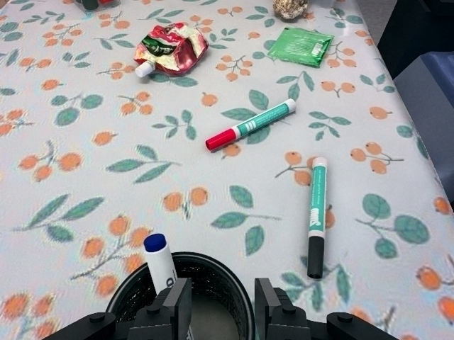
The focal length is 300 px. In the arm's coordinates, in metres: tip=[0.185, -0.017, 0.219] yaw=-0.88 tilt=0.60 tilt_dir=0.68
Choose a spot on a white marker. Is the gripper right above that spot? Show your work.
White marker: pixel (159, 265)
Where the gripper would land: (223, 337)
Gap right in the image ≈ -0.038 m
Gap up in the image ≈ 0.025 m
Image right, in the arm's axes = (cos(yaw), sin(yaw)) = (cos(-0.88), sin(-0.88)) = (0.637, -0.771)
Image up, in the arm's axes = (-sin(yaw), cos(yaw)) = (0.771, 0.637)
Move = gap right · image right + gap up · image up = -0.038 · (0.637, -0.771) + 0.025 · (0.771, 0.637) = (-0.005, 0.045) m
Goal = tip + move = (0.185, -0.017) + (-0.005, 0.045) = (0.180, 0.028) m
Length of the move = √((-0.005)² + 0.045²) = 0.045 m
Lined up (within 0.02 m)? 0.045 ≥ 0.02, so no
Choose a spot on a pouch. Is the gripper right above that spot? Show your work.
Pouch: pixel (183, 53)
Where the gripper would land: (223, 337)
Gap right in the image ≈ -0.063 m
Gap up in the image ≈ 0.379 m
Image right, in the arm's axes = (cos(yaw), sin(yaw)) = (cos(-0.88), sin(-0.88)) = (0.637, -0.771)
Image up, in the arm's axes = (-sin(yaw), cos(yaw)) = (0.771, 0.637)
Move = gap right · image right + gap up · image up = -0.063 · (0.637, -0.771) + 0.379 · (0.771, 0.637) = (0.252, 0.290) m
Goal = tip + move = (0.185, -0.017) + (0.252, 0.290) = (0.437, 0.273) m
Length of the move = √(0.252² + 0.290²) = 0.384 m
Lined up (within 0.02 m)? 0.384 ≥ 0.02, so no
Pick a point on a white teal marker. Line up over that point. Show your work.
White teal marker: pixel (319, 162)
Where the gripper would land: (223, 337)
Gap right in the image ≈ 0.110 m
Gap up in the image ≈ 0.176 m
Image right, in the arm's axes = (cos(yaw), sin(yaw)) = (cos(-0.88), sin(-0.88)) = (0.637, -0.771)
Image up, in the arm's axes = (-sin(yaw), cos(yaw)) = (0.771, 0.637)
Move = gap right · image right + gap up · image up = 0.110 · (0.637, -0.771) + 0.176 · (0.771, 0.637) = (0.206, 0.027) m
Goal = tip + move = (0.185, -0.017) + (0.206, 0.027) = (0.391, 0.010) m
Length of the move = √(0.206² + 0.027²) = 0.208 m
Already lined up (within 0.02 m)? 0.208 ≥ 0.02, so no
